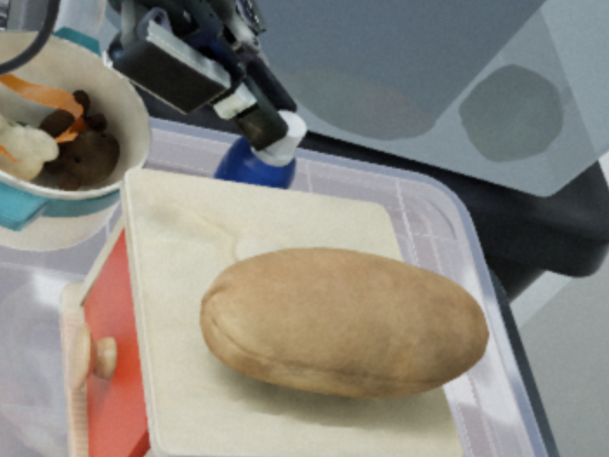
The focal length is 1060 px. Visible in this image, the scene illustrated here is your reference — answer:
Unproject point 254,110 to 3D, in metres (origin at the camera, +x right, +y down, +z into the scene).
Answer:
(-0.026, -0.061, 0.552)

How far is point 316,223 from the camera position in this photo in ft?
1.783

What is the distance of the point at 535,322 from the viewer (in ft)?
6.035

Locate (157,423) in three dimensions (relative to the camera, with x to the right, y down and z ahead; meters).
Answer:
(-0.060, 0.078, 0.431)

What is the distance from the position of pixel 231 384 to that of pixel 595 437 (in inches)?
52.25

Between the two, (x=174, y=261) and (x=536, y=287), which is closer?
(x=174, y=261)

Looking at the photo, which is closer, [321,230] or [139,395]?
[139,395]

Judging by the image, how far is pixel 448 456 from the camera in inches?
19.39

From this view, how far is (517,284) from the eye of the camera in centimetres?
100.5

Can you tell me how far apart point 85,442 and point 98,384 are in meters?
0.029

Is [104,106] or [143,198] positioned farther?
[104,106]

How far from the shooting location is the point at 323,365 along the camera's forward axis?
1.432ft

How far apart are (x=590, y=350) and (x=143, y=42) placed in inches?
53.74

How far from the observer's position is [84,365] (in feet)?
1.588

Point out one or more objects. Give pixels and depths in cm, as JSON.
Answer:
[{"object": "brown oval toy", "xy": [354, 303], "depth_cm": 43.9}]

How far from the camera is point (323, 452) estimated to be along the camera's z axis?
1.513 ft

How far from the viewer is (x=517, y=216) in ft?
2.979

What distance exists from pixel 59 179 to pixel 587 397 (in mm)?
1269
